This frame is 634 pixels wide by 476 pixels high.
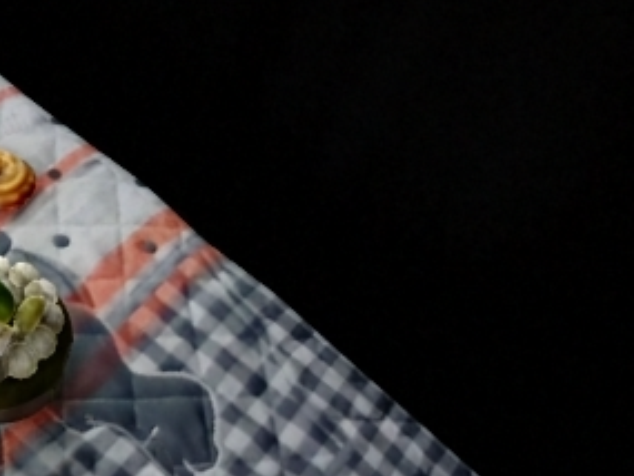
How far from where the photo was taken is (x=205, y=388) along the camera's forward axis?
32.6 cm

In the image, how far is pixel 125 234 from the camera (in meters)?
0.36

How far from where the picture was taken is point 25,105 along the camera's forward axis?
15.35 inches

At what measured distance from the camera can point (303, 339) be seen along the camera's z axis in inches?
14.32

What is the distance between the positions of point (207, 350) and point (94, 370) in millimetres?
58

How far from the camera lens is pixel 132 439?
0.30 meters

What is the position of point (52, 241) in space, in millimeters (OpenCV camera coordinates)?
(-137, 2, 342)

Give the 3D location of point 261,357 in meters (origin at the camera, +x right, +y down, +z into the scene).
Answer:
(-0.027, 0.060, 0.348)

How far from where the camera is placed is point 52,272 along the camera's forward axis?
1.086ft

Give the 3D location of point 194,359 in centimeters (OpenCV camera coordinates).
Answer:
(-5.9, 6.0, 33.3)

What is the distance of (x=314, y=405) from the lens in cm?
34.3

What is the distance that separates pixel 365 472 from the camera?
13.06 inches

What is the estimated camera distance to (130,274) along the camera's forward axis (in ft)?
1.14

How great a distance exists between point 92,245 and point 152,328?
5.7 cm
